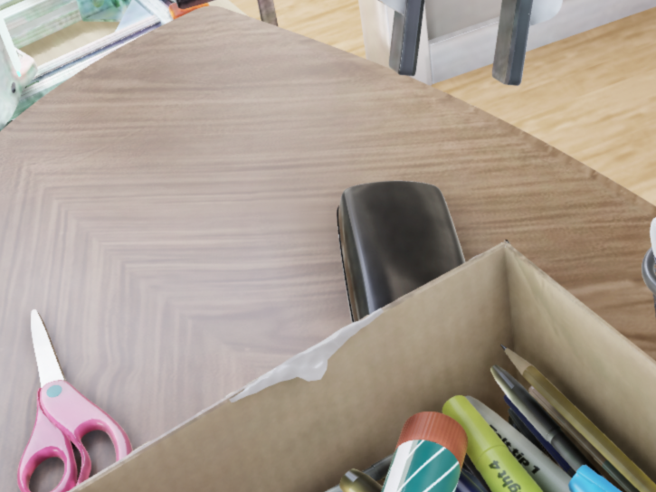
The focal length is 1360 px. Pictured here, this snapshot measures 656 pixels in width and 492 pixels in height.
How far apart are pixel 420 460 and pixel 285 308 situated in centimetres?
19.4

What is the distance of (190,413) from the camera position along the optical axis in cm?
63.9

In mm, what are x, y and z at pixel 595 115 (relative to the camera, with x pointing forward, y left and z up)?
(2302, -454, 222)

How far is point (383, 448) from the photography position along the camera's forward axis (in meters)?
0.560

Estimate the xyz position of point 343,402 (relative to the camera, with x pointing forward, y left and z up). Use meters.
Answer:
(0.530, -0.006, -0.061)

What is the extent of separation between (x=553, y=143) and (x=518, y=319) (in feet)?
5.722

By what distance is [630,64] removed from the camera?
2.395m

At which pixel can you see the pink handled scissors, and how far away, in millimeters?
(55, 414), 641 millimeters

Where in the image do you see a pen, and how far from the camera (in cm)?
(551, 436), 52.7 cm

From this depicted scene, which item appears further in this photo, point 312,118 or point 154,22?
point 154,22

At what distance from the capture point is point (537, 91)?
7.780 ft

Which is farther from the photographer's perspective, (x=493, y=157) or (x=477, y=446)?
(x=493, y=157)

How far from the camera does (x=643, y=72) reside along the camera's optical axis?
2.372 metres

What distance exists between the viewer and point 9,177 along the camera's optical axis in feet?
2.633

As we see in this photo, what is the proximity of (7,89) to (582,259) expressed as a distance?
58.3cm

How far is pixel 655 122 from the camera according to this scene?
7.439ft

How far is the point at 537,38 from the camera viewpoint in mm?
2455

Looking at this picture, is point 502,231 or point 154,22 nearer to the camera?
point 502,231

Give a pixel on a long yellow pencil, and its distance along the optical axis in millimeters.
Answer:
(641, 485), 495 millimeters

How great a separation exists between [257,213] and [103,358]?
12.4cm
